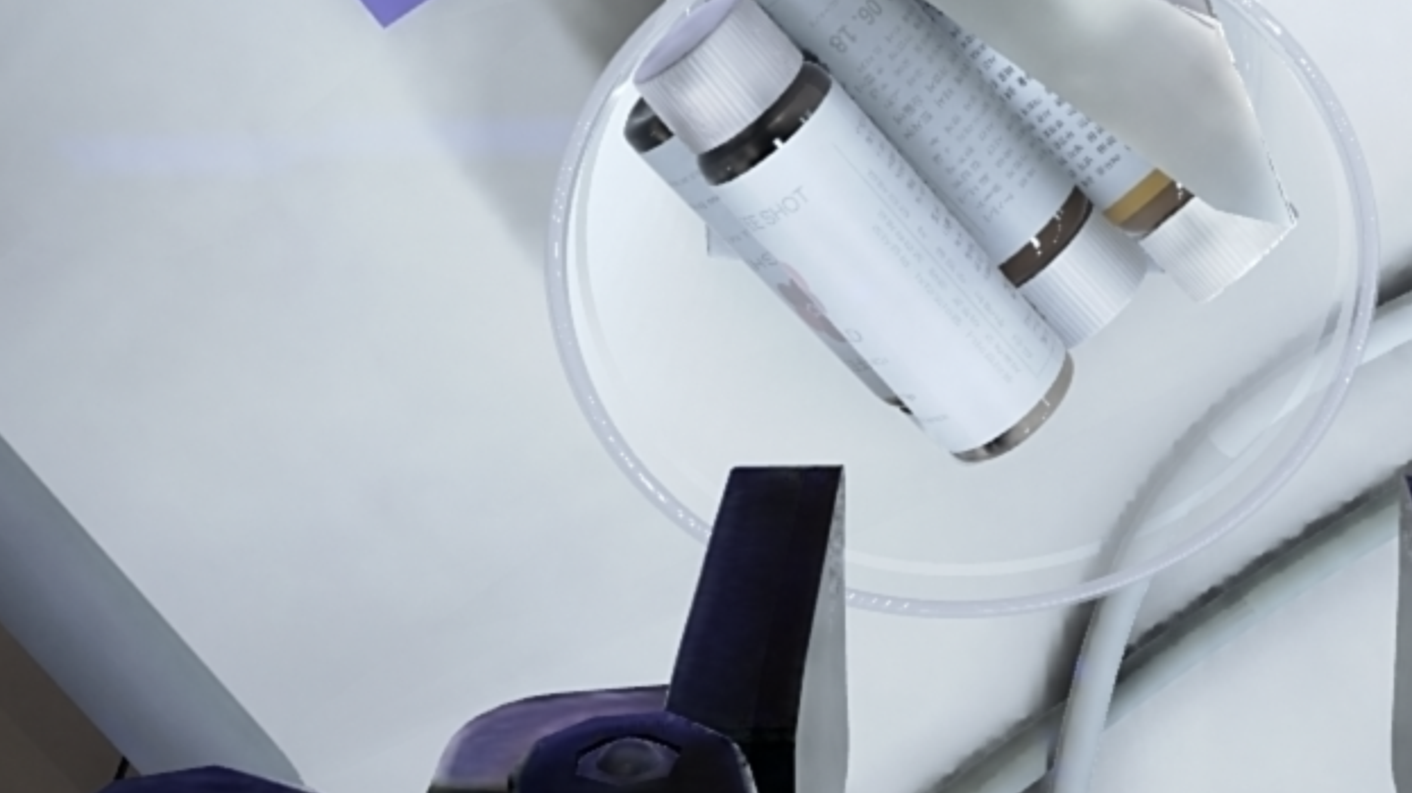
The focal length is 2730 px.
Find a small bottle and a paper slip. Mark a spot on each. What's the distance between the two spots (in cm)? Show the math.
Small bottle: at (903, 311), depth ≈ 39.5 cm
Paper slip: at (1179, 91), depth ≈ 39.7 cm
Gap in the image plane ≈ 5.1 cm
Depth gap = 39.7 - 39.5 = 0.2 cm
Total distance = sqrt(gap in the image plane^2 + depth gap^2) = sqrt(5.1^2 + 0.2^2) = 5.1 cm
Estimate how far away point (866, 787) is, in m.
0.52
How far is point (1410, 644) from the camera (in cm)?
17.0
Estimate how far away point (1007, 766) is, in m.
0.51
